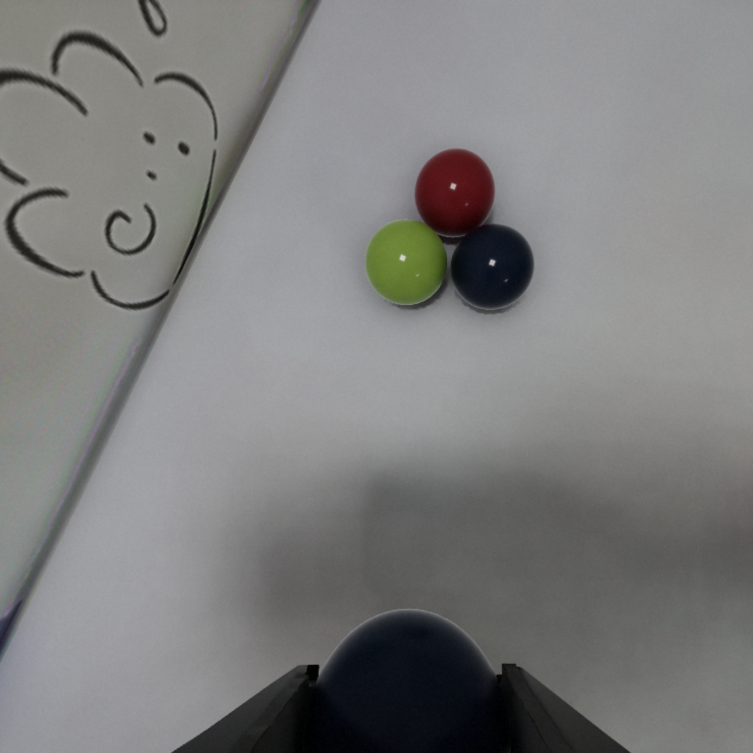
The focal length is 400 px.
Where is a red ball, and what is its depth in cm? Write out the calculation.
Pixel: (469, 197)
Edge pixels: (413, 192), (495, 192)
Apparent span = 495 − 413 = 82 px
True span ≈ 3.4 cm
Distance from the camera = focal length × true span ÷ apparent span = 400 × 3.4 ÷ 82 = 16.6 cm
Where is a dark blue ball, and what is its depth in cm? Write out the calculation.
Pixel: (489, 250)
Edge pixels: (492, 223), (492, 309)
Apparent span = 309 − 223 = 86 px
True span ≈ 3.5 cm
Distance from the camera = focal length × true span ÷ apparent span = 400 × 3.5 ÷ 86 = 16.3 cm
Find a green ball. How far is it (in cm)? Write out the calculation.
Pixel: (405, 274)
Edge pixels: (405, 218), (405, 304)
Apparent span = 304 − 218 = 86 px
True span ≈ 3.5 cm
Distance from the camera = focal length × true span ÷ apparent span = 400 × 3.5 ÷ 86 = 16.3 cm
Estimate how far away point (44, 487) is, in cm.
16.8
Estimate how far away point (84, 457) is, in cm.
18.3
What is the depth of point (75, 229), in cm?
14.1
